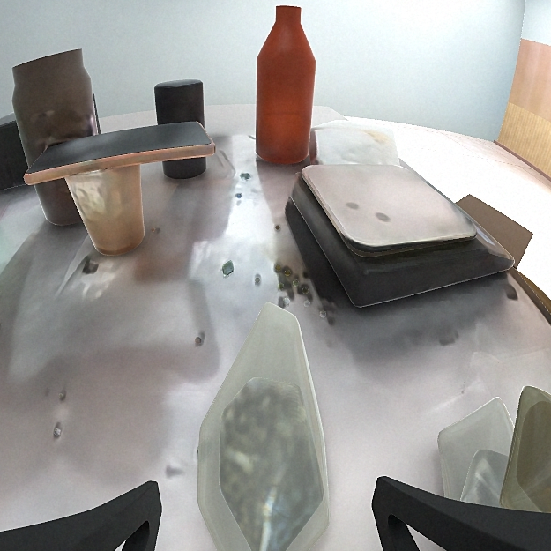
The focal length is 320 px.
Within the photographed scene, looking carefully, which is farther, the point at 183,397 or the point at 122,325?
the point at 122,325

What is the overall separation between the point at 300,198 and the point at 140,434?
261 mm

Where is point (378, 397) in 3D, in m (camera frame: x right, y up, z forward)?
(0.065, -0.076, 0.183)

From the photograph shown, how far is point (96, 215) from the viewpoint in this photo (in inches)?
9.08

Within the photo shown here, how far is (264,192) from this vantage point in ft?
1.215

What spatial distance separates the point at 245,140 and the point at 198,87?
0.199m

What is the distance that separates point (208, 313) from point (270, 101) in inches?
12.07

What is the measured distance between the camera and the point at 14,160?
35.0 cm

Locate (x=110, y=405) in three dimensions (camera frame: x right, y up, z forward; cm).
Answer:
(-9.8, -7.9, 16.2)

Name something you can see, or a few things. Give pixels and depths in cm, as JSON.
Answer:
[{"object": "pale green bag", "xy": [249, 429], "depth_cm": 13.4}, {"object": "orange bottle", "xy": [281, 101], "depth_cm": 37.8}, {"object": "phone", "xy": [112, 147], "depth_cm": 22.2}, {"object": "brown cylindrical container", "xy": [42, 88], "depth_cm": 20.1}]

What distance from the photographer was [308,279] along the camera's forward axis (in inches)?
10.21

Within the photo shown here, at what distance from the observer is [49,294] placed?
0.224 m

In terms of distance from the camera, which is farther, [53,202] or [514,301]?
[53,202]

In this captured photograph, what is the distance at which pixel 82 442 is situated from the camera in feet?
0.465

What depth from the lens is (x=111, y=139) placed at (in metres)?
0.239

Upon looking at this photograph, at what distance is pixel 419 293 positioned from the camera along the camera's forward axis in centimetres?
25.1

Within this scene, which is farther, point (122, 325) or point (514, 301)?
point (514, 301)

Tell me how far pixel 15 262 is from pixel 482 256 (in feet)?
1.506
